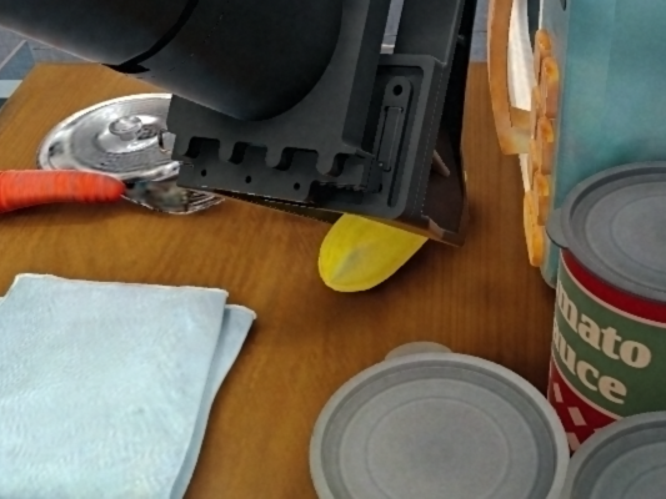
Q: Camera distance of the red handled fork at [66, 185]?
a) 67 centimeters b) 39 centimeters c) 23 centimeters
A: b)
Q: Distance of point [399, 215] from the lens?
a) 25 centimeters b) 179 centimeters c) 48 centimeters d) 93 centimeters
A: a)
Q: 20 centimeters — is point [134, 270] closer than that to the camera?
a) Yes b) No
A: b)
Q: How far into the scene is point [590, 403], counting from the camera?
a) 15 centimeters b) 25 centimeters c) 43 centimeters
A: b)
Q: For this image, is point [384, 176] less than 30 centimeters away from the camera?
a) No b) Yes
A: b)
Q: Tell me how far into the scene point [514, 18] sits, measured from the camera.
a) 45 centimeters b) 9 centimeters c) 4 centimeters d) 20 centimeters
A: a)
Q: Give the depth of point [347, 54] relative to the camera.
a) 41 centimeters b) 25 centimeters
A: b)
